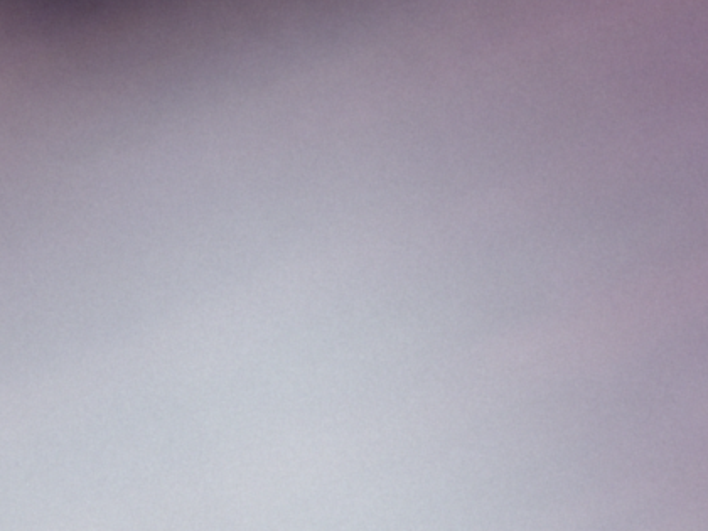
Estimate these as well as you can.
The camera is separated from point [5, 75] by 29.4 cm.
Measured from the camera, point [589, 64] is 29.7 cm away.
The depth of point [354, 257] is 28.6 cm.
The Euclidean distance from point [541, 101] to point [589, 64] measures 1.0 cm.
From where the picture was taken, point [541, 101] is about 29.5 cm away.
